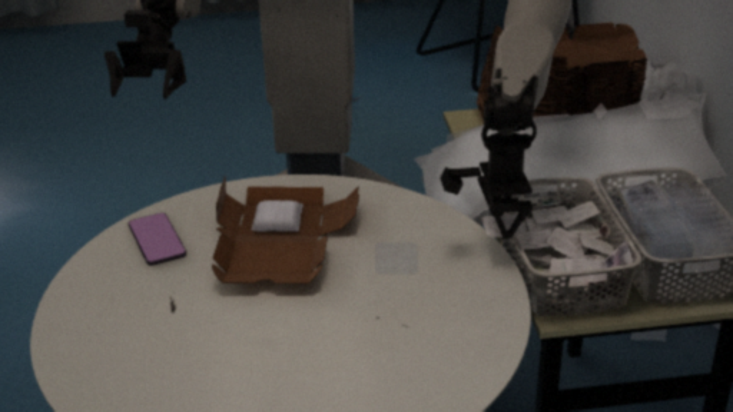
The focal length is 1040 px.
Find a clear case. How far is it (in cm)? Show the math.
Location: (390, 255)
Edge pixels: (375, 258), (417, 258)
Size in pixels = 417 - 375 = 42 px
Actual size ≈ 7.2 cm
Depth = focal length · actual size / size in pixels = 1040 · 7.2 / 42 = 178.3 cm
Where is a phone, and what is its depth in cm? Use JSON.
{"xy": [161, 248], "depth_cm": 181.4}
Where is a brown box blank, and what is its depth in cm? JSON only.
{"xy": [256, 261], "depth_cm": 176.1}
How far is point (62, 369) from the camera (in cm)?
156.4
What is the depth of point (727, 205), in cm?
317.3
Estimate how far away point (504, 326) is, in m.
1.629
